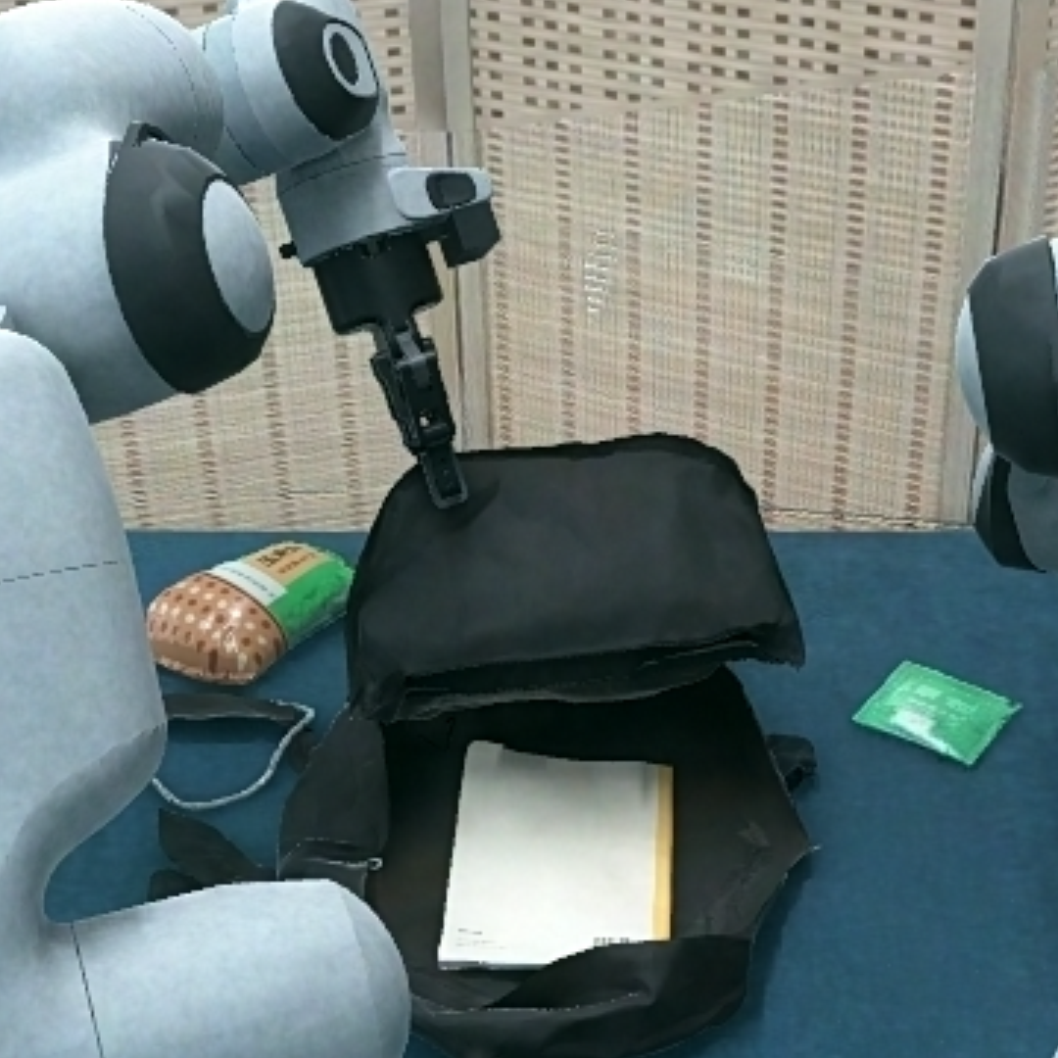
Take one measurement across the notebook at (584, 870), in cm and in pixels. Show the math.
Real size ≈ 14.6 cm
Opposite edges: (453, 853), (669, 881)
Apparent size = √((669 - 453)² + (881 - 853)²) = 218 px
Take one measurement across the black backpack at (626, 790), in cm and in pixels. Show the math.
Real size ≈ 33.7 cm
Opposite edges: (347, 623), (782, 884)
Apparent size = √((782 - 347)² + (884 - 623)²) = 507 px
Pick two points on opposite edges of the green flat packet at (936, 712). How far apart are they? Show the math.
Real size ≈ 9.5 cm
Opposite edges: (879, 690), (996, 736)
Apparent size = √((996 - 879)² + (736 - 690)²) = 126 px
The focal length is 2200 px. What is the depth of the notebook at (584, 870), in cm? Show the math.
Depth = focal length × real size / apparent size = 2200 × 14.6 / 218 = 147.3 cm
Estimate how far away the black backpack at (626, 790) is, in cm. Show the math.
Depth = focal length × real size / apparent size = 2200 × 33.7 / 507 = 146.2 cm
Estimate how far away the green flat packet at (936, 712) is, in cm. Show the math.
Depth = focal length × real size / apparent size = 2200 × 9.5 / 126 = 165.9 cm
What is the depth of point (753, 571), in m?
1.44
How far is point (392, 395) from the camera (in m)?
1.40
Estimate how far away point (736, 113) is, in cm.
174.3
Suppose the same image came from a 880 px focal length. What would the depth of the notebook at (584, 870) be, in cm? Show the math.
Depth = focal length × real size / apparent size = 880 × 14.6 / 218 = 58.9 cm
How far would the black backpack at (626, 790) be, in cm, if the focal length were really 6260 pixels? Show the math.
Depth = focal length × real size / apparent size = 6260 × 33.7 / 507 = 416.1 cm
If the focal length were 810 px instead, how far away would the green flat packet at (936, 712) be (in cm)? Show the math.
Depth = focal length × real size / apparent size = 810 × 9.5 / 126 = 61.1 cm
